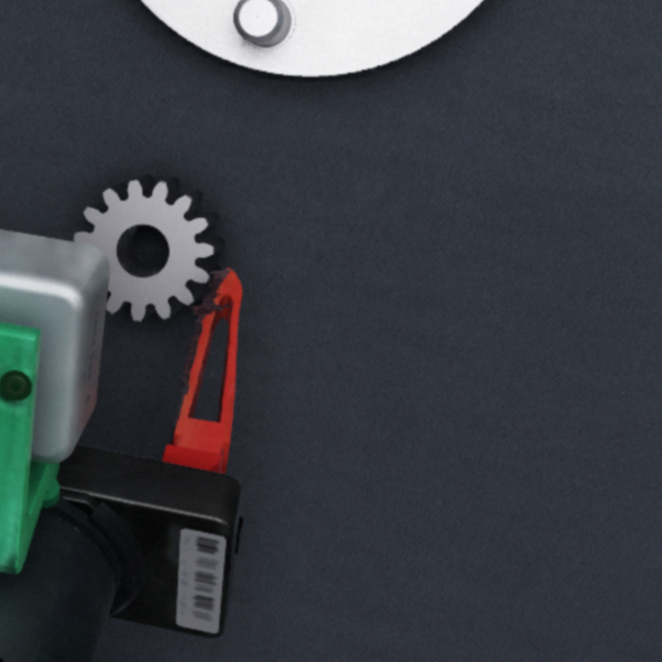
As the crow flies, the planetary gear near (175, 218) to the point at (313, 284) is 51mm.
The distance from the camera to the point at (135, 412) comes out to 532mm.
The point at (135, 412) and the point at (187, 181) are 74mm apart.
